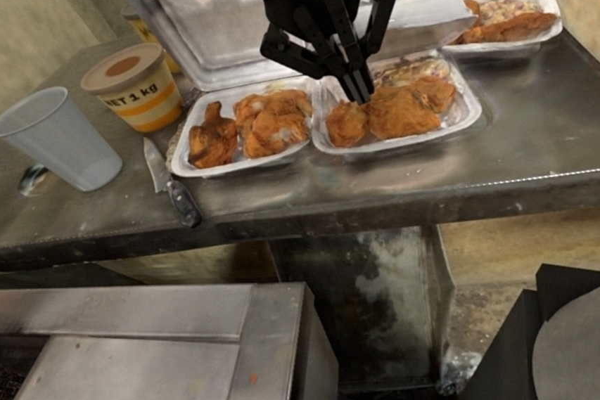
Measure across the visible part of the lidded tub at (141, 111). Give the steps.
Physical size ≈ 10.7 cm
Edges: (120, 116), (176, 86)
Size in pixels = √((176 - 120)² + (116 - 86)²) = 64 px
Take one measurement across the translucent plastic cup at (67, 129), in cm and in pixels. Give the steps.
Physical size ≈ 9.4 cm
Edges: (44, 166), (80, 110)
Size in pixels = √((80 - 44)² + (166 - 110)²) = 67 px
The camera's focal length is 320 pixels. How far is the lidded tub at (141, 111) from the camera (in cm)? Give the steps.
Distance from the camera = focal length × physical size / size in pixels = 320 × 10.7 / 64 = 53.5 cm
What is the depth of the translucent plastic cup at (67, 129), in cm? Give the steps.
Distance from the camera = focal length × physical size / size in pixels = 320 × 9.4 / 67 = 44.9 cm
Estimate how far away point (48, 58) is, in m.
0.929
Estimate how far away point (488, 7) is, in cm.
52.0
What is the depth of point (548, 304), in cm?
24.5
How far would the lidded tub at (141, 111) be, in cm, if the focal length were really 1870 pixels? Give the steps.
Distance from the camera = focal length × physical size / size in pixels = 1870 × 10.7 / 64 = 312.6 cm
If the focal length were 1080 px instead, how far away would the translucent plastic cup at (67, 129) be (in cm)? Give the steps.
Distance from the camera = focal length × physical size / size in pixels = 1080 × 9.4 / 67 = 151.5 cm
